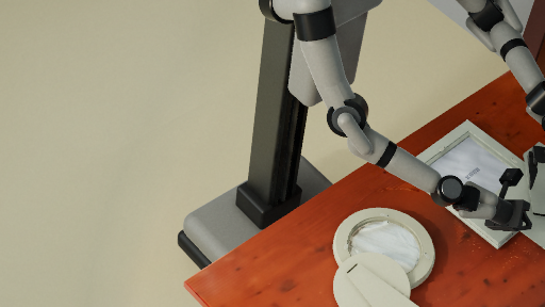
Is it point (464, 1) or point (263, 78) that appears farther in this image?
point (263, 78)

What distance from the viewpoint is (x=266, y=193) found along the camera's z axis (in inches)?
126.24

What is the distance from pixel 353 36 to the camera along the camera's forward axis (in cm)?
267.7

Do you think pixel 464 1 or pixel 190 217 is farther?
pixel 190 217

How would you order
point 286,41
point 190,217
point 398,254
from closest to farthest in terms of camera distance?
point 398,254 → point 286,41 → point 190,217

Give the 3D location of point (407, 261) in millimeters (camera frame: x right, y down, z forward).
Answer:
(312, 250, 2558)

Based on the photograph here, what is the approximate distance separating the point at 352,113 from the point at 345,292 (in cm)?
40.3

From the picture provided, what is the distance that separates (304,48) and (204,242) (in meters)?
1.030

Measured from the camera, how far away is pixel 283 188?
10.523ft

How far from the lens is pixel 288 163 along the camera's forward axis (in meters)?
3.126

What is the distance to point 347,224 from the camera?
102.58 inches

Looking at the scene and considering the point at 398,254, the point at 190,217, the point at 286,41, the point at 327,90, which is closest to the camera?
the point at 327,90

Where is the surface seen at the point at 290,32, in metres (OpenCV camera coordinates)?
(0.043, -0.298, 2.729)

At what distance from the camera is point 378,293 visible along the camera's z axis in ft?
8.127

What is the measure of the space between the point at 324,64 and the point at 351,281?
0.497 meters

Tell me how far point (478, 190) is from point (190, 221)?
1.072 meters

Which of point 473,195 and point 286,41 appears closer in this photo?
point 473,195

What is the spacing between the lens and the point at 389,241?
259.7 centimetres

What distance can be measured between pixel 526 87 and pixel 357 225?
19.88 inches

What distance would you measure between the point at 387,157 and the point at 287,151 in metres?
0.676

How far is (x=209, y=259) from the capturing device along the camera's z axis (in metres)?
3.281

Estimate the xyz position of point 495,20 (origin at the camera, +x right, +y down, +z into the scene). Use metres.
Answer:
(0.534, -0.317, 2.647)

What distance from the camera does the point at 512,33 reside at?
2620 mm
